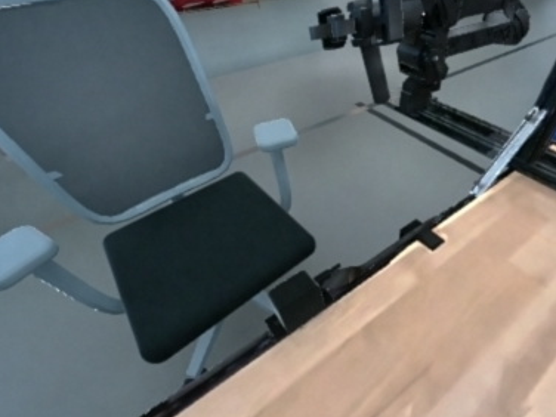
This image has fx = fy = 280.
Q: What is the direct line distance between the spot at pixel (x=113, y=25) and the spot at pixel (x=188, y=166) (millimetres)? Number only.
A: 392
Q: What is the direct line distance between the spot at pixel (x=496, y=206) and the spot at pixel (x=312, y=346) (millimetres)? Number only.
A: 326
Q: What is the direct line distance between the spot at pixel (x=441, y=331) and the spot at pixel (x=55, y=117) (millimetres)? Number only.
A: 950
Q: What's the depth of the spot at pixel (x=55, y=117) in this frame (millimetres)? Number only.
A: 836
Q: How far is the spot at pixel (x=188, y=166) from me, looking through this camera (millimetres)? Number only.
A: 1034
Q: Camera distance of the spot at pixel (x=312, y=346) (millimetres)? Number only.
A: 285
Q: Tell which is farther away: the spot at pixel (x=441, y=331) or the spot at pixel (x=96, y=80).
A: spot at pixel (x=96, y=80)
